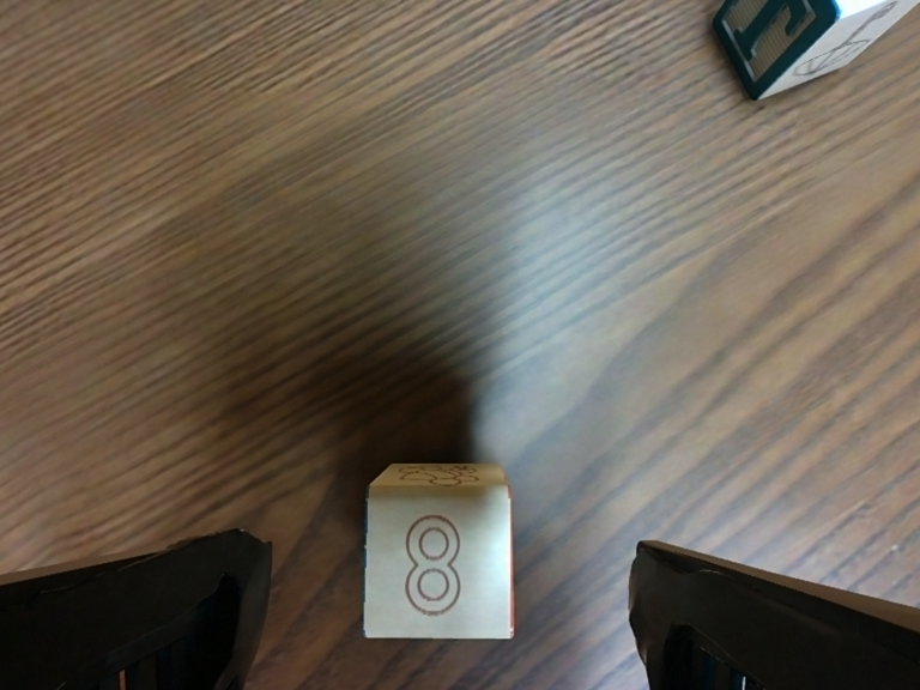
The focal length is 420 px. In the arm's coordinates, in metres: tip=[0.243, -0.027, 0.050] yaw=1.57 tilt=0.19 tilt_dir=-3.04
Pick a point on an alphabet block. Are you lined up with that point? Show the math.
Alphabet block: pixel (433, 576)
Going straight down, the gripper lands at: (452, 537)
Offset right in the picture ≈ -0.003 m
Offset up in the picture ≈ -0.007 m
Picture right, in the arm's axes = (cos(yaw), sin(yaw)) = (cos(1.57), sin(1.57)) = (0.001, 1.000)
Picture up, in the arm's axes = (-sin(yaw), cos(yaw)) = (-1.000, 0.001)
Move = offset right × picture right + offset up × picture up = -0.003 × (0.001, 1.000) + (-0.007) × (-1.000, 0.001) = (0.007, -0.003) m
Goal = tip + move = (0.243, -0.027) + (0.007, -0.003) = (0.250, -0.030) m
Length of the move = √(0.007² + (-0.003)²) = 0.008 m
Lined up (within 0.02 m)? 0.008 < 0.02, so yes
